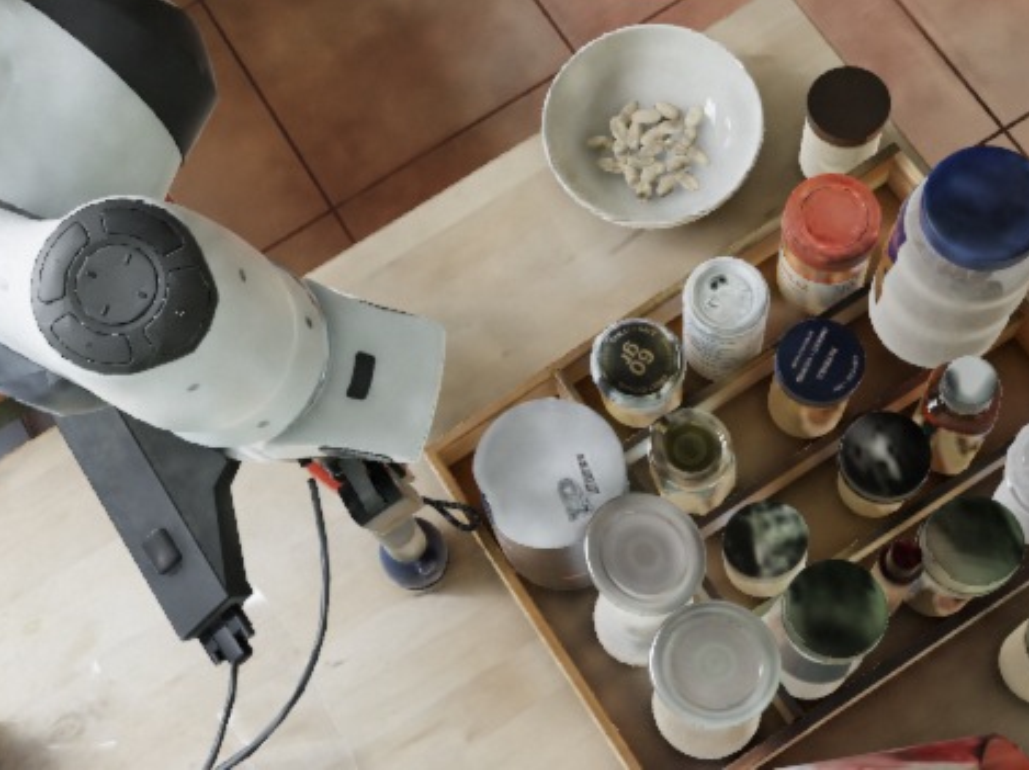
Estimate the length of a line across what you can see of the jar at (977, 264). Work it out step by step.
Physical size ≈ 8.3 cm
Edges: (895, 223), (1027, 289)
Size in the image = √((1027 - 895)² + (289 - 223)²) = 148 px
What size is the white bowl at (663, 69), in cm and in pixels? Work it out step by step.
Physical size ≈ 14.4 cm
Edges: (541, 126), (763, 126)
Size in the image = 763 - 541 = 222 px
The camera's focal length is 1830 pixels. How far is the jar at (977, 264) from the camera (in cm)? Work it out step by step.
Distance from the camera = focal length × physical size / size in the image = 1830 × 8.3 / 148 = 102.6 cm
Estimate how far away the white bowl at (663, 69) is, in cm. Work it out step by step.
Distance from the camera = focal length × physical size / size in the image = 1830 × 14.4 / 222 = 118.7 cm
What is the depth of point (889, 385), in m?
1.152
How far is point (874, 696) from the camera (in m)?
1.097
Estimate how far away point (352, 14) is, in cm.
234.7
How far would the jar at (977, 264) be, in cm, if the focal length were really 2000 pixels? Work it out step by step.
Distance from the camera = focal length × physical size / size in the image = 2000 × 8.3 / 148 = 112.2 cm
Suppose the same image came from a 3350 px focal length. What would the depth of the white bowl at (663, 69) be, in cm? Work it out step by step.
Distance from the camera = focal length × physical size / size in the image = 3350 × 14.4 / 222 = 217.3 cm
